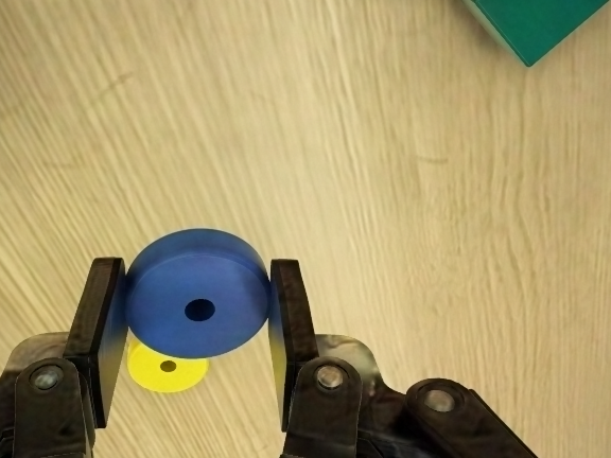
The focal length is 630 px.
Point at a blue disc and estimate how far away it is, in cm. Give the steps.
Position in the image: (174, 279)
Opposite edges: (124, 293), (271, 293)
Size in pixels = 271 - 124 = 147 px
True size ~ 3.6 cm
Distance from the camera = focal length * true size / size in pixels = 630 * 3.6 / 147 = 15.4 cm
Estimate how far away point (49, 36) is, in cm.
22.3
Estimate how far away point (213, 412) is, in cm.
34.5
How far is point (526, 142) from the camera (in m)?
0.26
